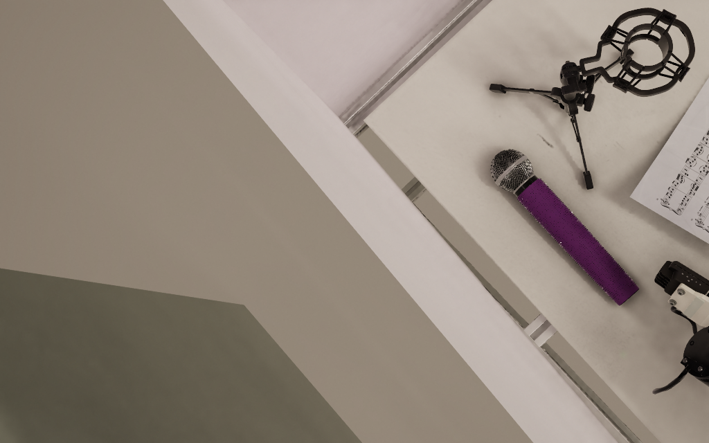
Along the camera's viewing axis, the black microphone tripod stand @ <570, 105> is 1.23 meters out.
From the lens, the purple glitter microphone @ <536, 201> is about 1.27 meters away.
From the lens, the spot at pixel <547, 86> is about 1.33 meters away.
